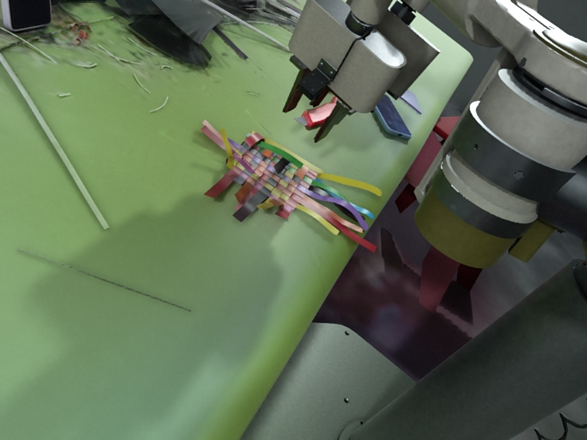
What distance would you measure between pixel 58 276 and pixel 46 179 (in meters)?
0.132

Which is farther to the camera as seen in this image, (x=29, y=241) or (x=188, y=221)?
(x=188, y=221)

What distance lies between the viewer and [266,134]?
94.5cm

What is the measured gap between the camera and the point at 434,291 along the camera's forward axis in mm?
2195

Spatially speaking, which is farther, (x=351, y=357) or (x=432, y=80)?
(x=432, y=80)

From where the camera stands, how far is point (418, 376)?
1.944 metres

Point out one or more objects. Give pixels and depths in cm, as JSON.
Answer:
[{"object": "multicoloured woven mat", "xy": [293, 189], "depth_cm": 87.0}, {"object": "long thin stick", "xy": [64, 158], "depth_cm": 66.1}, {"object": "phone", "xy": [387, 118], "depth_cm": 122.9}]

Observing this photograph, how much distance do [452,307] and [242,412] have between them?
191.9 centimetres

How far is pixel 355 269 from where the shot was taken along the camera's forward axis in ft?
7.135

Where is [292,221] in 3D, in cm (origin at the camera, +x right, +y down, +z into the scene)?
(-0.2, 0.3, 81.7)

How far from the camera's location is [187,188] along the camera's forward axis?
2.452ft

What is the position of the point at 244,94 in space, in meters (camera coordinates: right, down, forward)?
(-0.085, -0.221, 1.001)

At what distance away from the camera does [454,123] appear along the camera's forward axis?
80.25 inches

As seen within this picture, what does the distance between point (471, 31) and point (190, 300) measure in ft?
1.288

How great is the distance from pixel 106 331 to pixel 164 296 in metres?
0.080

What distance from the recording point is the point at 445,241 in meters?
0.368

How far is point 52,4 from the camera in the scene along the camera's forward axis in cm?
86.4

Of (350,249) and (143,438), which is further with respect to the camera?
(350,249)
